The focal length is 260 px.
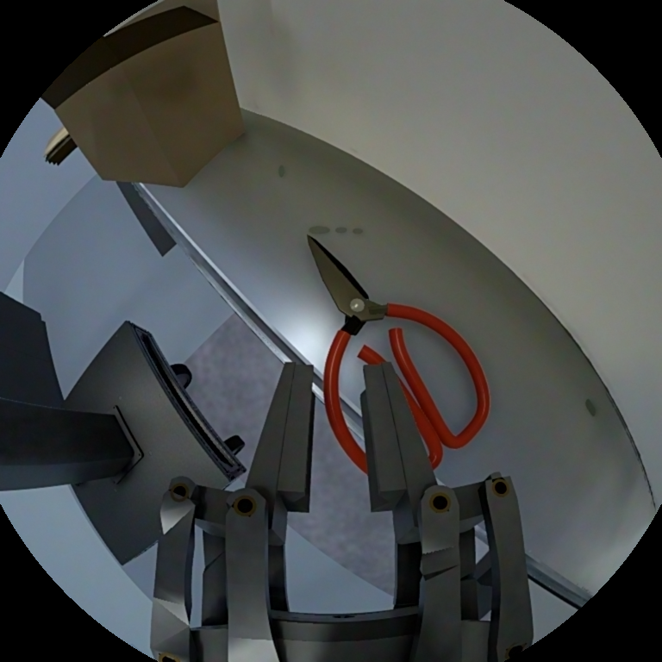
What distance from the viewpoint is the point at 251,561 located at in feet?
0.127

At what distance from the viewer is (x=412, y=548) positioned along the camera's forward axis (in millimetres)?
60

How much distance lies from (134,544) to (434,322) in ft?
3.073

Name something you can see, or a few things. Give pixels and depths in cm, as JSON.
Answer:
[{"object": "red handled scissors", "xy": [354, 302], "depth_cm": 14.1}, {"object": "brown cardboard box", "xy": [148, 115], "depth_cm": 10.7}]

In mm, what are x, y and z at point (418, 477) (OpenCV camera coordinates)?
(25, 42, 62)

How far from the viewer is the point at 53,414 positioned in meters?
0.296

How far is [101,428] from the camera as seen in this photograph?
16.76 inches

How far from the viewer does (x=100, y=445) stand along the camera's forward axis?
0.386 meters

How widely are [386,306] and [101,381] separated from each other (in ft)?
2.817

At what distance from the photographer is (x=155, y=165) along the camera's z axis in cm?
16.0

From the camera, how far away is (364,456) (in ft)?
0.383

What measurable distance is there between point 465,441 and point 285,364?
103 mm

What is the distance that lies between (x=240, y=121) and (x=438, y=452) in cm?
33.4

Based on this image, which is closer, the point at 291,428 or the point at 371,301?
the point at 291,428

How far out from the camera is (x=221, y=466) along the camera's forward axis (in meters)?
0.524

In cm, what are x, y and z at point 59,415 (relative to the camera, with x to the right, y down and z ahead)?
(-59.3, 18.4, 31.4)

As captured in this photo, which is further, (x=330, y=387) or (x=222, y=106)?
(x=222, y=106)

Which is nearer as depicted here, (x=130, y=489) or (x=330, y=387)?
(x=330, y=387)
